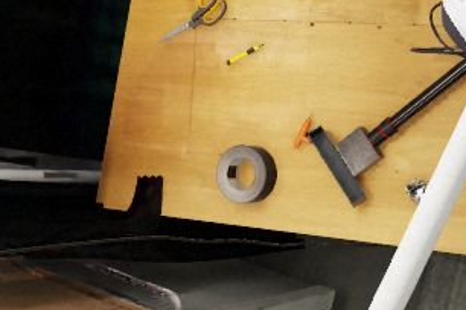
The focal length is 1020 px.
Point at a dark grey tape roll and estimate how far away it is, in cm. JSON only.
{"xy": [259, 163], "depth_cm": 217.2}
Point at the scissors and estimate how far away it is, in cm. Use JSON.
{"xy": [192, 22], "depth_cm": 231.1}
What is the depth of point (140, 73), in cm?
237.0
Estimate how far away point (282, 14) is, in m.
2.22
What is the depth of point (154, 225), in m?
2.32
